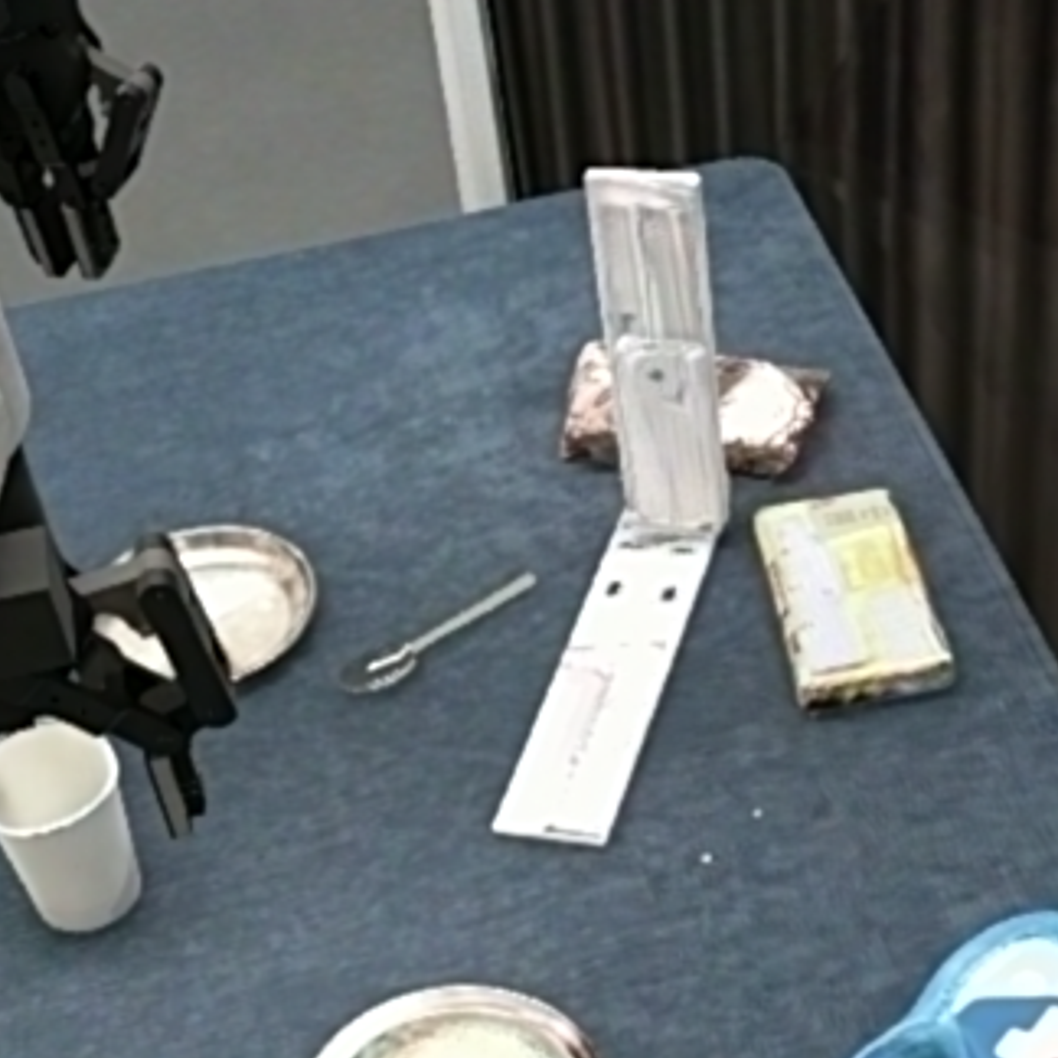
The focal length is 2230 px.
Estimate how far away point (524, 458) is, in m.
1.329
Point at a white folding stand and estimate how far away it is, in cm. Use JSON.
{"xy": [674, 422], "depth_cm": 120.3}
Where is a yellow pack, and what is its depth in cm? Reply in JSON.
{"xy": [840, 553], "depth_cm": 120.9}
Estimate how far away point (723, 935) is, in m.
1.060
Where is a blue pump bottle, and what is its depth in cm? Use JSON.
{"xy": [1049, 1023], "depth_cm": 92.4}
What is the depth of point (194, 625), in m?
0.643
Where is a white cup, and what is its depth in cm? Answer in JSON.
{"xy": [66, 850], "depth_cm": 105.4}
